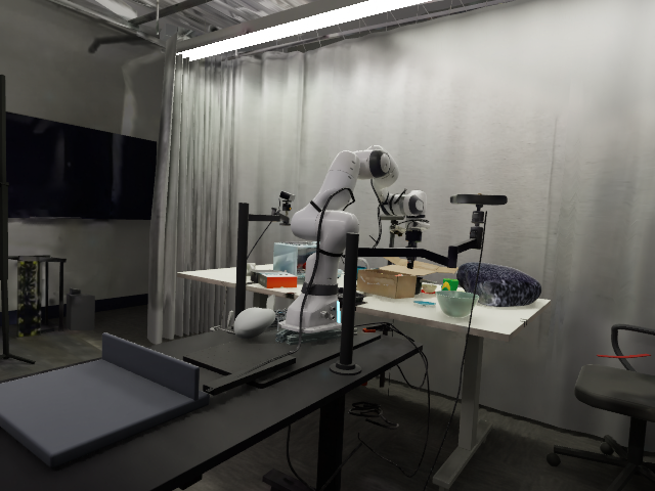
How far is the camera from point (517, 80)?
2498 millimetres

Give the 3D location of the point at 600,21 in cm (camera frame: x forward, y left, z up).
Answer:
(225.4, -142.9, 117.2)

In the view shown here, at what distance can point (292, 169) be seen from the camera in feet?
11.458

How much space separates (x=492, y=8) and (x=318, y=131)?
140.0 centimetres

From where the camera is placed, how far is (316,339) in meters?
1.392

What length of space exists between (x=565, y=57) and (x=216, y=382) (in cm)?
247.9

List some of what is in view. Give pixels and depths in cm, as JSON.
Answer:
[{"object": "light grey ovoid", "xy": [256, 321], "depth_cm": 132.7}, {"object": "light green bowl", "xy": [446, 299], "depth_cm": 163.9}, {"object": "dark grey slab", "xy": [84, 400], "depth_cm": 85.7}, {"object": "brown cardboard box", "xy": [422, 268], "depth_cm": 223.2}]

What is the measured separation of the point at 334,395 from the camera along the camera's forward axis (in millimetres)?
1025

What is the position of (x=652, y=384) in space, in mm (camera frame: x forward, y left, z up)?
(1907, -1440, -615)

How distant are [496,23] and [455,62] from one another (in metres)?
0.303

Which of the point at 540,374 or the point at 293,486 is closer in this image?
the point at 293,486

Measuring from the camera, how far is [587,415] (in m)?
2.353

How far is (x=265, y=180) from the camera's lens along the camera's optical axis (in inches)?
142.64

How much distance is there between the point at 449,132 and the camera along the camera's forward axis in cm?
273.8

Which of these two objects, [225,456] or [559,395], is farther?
[559,395]

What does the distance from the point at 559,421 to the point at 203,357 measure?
2.160m

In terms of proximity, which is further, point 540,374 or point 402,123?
point 402,123

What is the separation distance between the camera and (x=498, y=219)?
2579 mm
